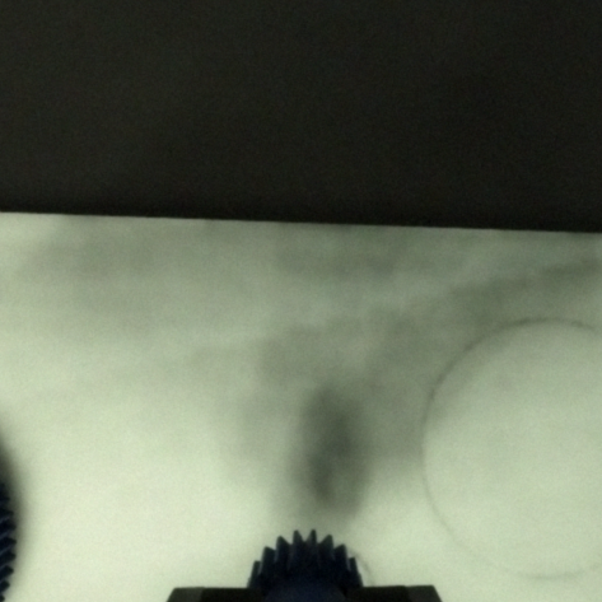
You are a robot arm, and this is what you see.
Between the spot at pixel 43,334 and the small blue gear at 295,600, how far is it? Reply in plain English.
The small blue gear at 295,600 and the spot at pixel 43,334 sit about 80 mm from each other.
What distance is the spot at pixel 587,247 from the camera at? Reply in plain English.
Along the camera's viewing axis, the spot at pixel 587,247 is 112 mm out.
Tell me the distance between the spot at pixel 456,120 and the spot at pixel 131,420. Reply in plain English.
The distance of the spot at pixel 456,120 from the spot at pixel 131,420 is about 108 mm.
